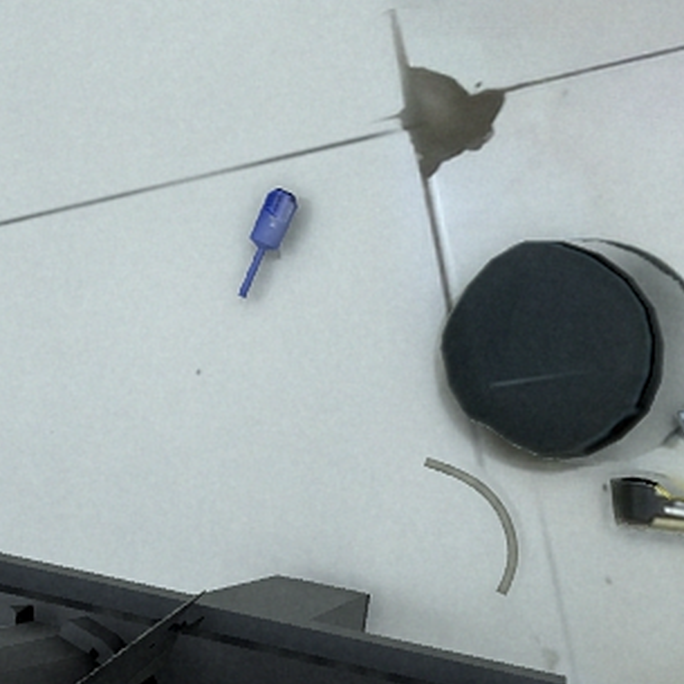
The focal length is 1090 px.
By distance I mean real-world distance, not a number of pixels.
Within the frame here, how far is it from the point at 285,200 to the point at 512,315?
0.129m

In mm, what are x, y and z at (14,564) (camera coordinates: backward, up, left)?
(-248, -51, 75)

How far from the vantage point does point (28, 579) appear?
24.7cm

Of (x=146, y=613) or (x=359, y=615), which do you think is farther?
(x=359, y=615)

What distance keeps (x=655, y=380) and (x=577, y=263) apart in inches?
2.30

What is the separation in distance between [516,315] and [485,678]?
26.4cm

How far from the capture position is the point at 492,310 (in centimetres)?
47.5

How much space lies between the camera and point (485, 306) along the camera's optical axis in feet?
1.563

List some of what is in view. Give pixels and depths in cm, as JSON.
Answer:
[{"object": "utility knife", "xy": [655, 514], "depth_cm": 48.4}, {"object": "round speaker", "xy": [512, 339], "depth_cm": 47.1}]

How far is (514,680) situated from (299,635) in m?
0.044

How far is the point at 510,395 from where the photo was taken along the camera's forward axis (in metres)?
0.469

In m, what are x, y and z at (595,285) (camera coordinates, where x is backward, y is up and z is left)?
(-0.468, 0.024, -0.107)

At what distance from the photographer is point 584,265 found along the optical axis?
1.549 feet

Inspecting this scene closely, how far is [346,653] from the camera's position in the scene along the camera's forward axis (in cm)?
23.1

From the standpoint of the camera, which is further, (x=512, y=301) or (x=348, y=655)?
(x=512, y=301)

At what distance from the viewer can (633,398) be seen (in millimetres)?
462

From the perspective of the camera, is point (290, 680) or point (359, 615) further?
point (359, 615)

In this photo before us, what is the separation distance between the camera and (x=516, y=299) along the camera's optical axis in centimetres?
47.3
